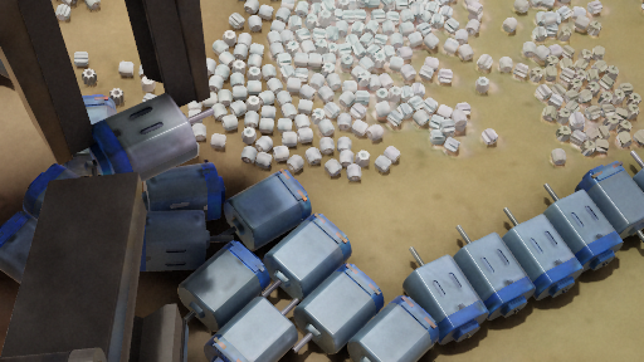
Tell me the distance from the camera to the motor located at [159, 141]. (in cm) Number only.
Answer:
27.2
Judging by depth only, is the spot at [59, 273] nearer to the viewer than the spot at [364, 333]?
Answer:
yes
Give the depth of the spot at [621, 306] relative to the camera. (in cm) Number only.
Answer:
36.0
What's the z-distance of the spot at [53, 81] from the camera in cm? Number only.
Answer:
25.8
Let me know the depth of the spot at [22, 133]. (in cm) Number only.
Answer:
36.0
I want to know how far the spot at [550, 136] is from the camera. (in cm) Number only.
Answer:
39.4
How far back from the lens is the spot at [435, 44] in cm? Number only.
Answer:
40.4
